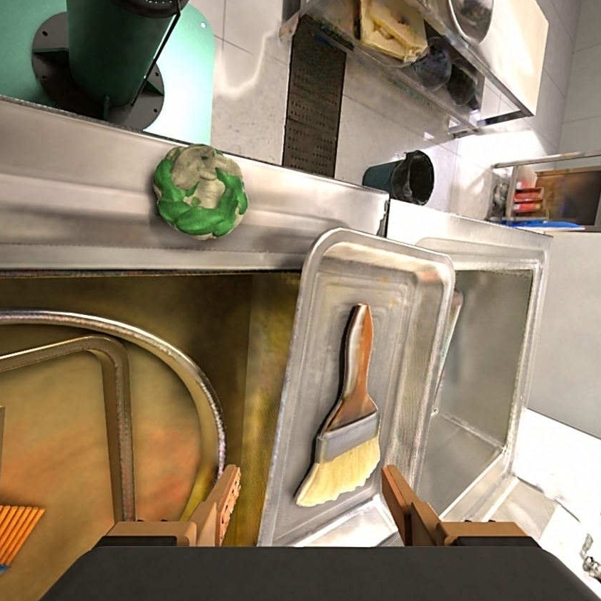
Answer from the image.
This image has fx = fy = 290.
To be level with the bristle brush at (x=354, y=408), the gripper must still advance 12.1 centimeters.
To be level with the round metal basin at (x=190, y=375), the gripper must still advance 12.9 centimeters.
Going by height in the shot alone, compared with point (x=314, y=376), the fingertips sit lower.
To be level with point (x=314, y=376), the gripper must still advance 9.8 centimeters.
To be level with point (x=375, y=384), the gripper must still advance 15.6 centimeters.
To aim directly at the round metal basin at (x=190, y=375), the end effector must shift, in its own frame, up.
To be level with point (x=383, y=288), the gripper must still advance 12.9 centimeters.
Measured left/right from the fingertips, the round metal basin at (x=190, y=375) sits 11.2 centimeters left.
